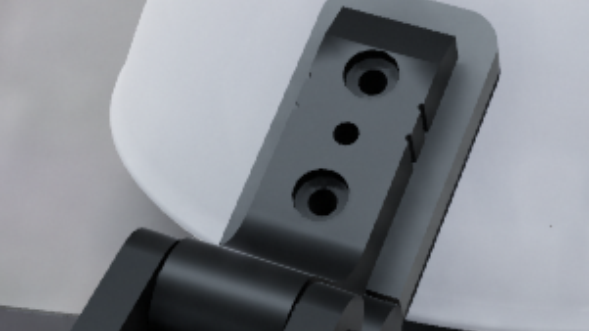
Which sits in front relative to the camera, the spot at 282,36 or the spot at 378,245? The spot at 378,245.
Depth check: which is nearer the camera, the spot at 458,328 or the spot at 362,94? The spot at 362,94.
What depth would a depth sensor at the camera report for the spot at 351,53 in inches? 9.1 in.
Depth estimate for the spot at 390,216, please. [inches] 8.9 in.
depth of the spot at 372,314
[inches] 8.5 in.
